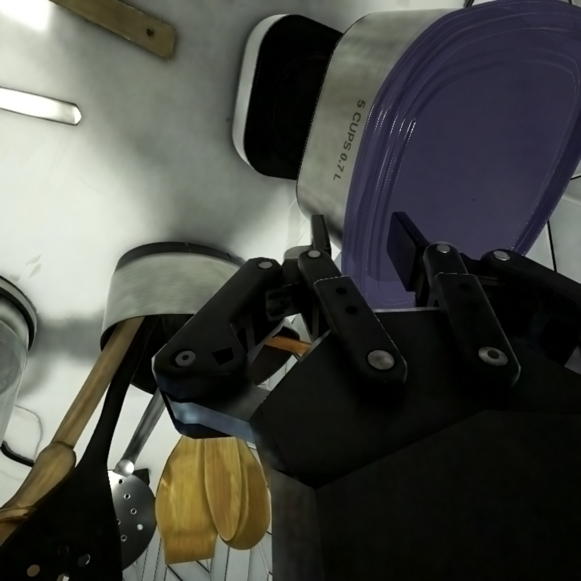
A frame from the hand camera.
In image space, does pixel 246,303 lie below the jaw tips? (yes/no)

yes

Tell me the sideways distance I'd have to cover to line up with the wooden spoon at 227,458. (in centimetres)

left by 9.4 centimetres

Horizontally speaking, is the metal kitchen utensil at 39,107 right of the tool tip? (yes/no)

no

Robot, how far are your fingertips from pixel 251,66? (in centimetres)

23.7 centimetres

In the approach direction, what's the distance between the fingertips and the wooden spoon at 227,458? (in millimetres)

23 millimetres

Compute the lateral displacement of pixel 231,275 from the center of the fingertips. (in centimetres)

left by 9.7 centimetres

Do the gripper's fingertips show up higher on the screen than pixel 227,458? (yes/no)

yes

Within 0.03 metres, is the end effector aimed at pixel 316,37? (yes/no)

no

